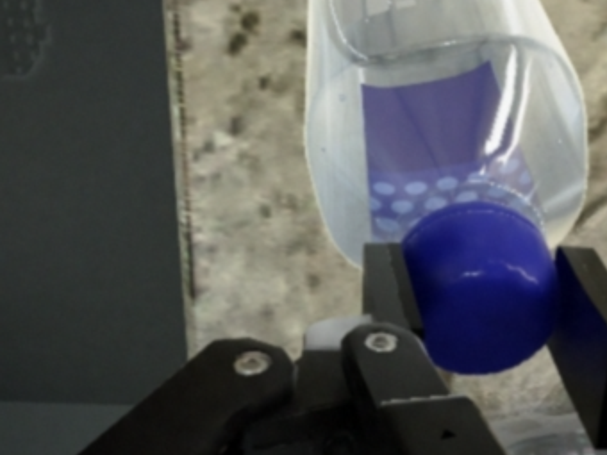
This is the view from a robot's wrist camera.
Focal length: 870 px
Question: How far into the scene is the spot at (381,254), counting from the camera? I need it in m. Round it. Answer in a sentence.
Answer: The picture puts the spot at (381,254) at a depth of 0.16 m.

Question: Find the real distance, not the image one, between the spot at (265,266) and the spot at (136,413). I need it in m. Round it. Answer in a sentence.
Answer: The estimated distance from the spot at (136,413) to the spot at (265,266) is 0.30 m.

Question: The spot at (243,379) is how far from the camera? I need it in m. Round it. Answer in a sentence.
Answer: The estimated depth of the spot at (243,379) from the camera is 0.11 m.

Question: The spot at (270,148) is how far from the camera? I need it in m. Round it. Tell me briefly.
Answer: The depth of the spot at (270,148) is 0.37 m.

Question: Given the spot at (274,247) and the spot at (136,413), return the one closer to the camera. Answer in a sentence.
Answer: Between the spot at (274,247) and the spot at (136,413), the one more in the foreground is the spot at (136,413).

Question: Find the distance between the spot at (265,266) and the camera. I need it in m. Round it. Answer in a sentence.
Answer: Seen from the camera, the spot at (265,266) lies at a depth of 0.41 m.

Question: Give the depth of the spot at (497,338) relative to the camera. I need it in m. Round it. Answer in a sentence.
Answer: From the viewpoint of this photo, the spot at (497,338) is 0.16 m away.

